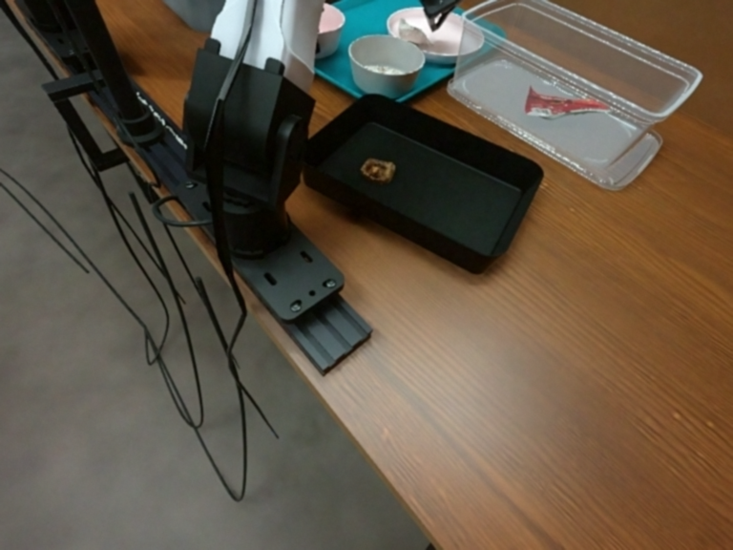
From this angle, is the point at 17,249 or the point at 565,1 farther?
the point at 17,249

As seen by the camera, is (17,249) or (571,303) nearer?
(571,303)

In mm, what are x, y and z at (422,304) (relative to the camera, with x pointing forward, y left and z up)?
(383, -59, -31)

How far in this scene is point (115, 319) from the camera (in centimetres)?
111.6

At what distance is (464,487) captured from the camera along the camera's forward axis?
0.293 m

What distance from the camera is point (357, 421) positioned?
0.312 meters

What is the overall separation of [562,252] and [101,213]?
1521 mm

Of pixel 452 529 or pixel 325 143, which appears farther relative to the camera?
pixel 325 143

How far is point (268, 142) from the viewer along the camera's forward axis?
25.0 centimetres

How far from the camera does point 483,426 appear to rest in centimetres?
32.1

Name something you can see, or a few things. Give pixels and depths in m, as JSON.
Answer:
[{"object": "clear lid", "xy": [632, 162], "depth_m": 0.549}, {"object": "crumpled white tissue", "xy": [417, 36], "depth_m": 0.658}, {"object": "clear plastic bin", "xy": [610, 74], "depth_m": 0.581}, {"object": "black tray", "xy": [466, 179], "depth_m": 0.494}, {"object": "grey bowl", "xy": [361, 51], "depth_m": 0.593}, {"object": "brown food scrap", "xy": [375, 165], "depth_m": 0.480}]

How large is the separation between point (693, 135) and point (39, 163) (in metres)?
2.041

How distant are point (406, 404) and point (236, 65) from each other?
0.958ft

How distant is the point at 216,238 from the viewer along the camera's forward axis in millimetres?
269

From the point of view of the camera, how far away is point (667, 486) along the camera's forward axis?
1.012 feet

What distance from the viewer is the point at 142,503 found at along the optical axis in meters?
0.872

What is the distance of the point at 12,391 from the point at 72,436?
228 millimetres

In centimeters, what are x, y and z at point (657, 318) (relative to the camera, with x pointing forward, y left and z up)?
(40.3, -32.5, -4.9)
